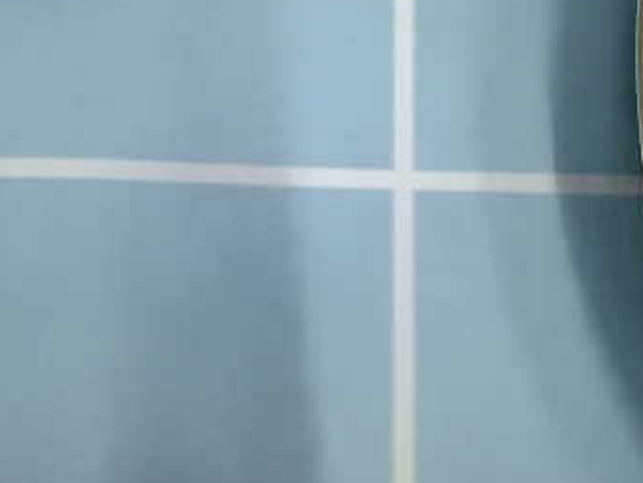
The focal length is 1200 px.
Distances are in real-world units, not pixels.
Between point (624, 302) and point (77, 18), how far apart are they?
0.09 metres

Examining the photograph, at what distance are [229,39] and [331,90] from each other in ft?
0.05

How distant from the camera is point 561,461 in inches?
6.48

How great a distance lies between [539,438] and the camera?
16.5 centimetres

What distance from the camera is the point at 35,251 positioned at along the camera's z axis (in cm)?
16.3

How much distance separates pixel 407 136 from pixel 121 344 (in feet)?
0.16

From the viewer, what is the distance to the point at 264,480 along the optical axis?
6.31 inches

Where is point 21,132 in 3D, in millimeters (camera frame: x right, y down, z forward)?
(-42, -15, 167)

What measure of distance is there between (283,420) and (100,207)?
3.9cm

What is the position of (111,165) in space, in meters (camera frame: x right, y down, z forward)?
(-0.029, -0.011, 0.166)

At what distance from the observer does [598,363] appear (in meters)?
0.17

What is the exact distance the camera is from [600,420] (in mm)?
166

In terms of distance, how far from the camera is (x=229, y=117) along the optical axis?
0.558 ft

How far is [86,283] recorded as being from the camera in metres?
0.16

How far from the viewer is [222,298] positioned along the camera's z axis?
0.539 ft

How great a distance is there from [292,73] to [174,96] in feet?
0.06

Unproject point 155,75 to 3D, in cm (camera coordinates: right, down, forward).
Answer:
(-2.4, -2.4, 17.0)
